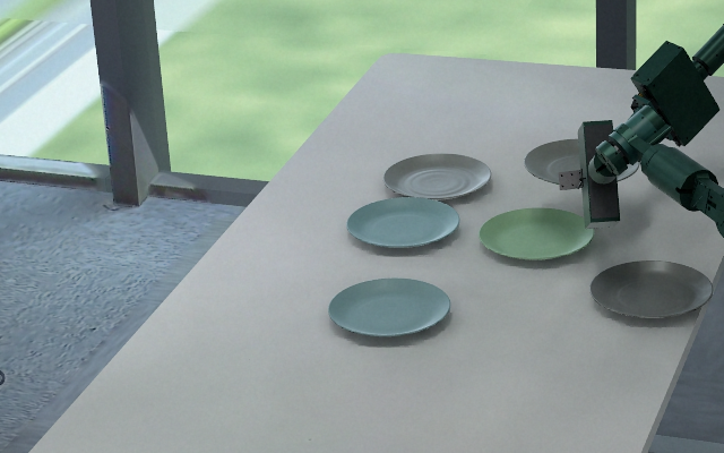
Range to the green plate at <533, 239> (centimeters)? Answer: 339 centimeters.
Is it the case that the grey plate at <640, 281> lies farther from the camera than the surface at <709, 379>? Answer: No.
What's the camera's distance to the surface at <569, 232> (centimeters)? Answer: 340 centimeters.
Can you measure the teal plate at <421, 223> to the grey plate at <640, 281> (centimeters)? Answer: 41 centimeters.
